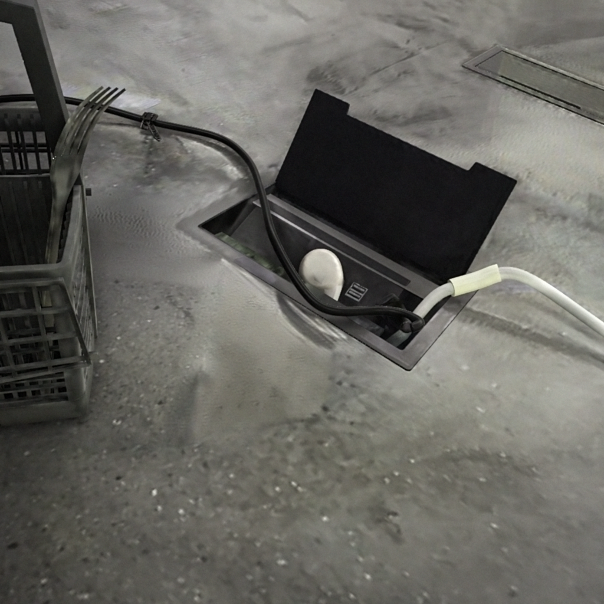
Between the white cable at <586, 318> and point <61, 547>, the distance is 388 millimeters.
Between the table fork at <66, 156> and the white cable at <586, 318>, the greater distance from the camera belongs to the white cable.
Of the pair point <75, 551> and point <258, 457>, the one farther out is point <258, 457>.
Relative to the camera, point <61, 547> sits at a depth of 293 millimeters.
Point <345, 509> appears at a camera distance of 331 millimeters.
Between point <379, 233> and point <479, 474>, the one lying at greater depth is point <379, 233>.
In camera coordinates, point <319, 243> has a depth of 514 millimeters.
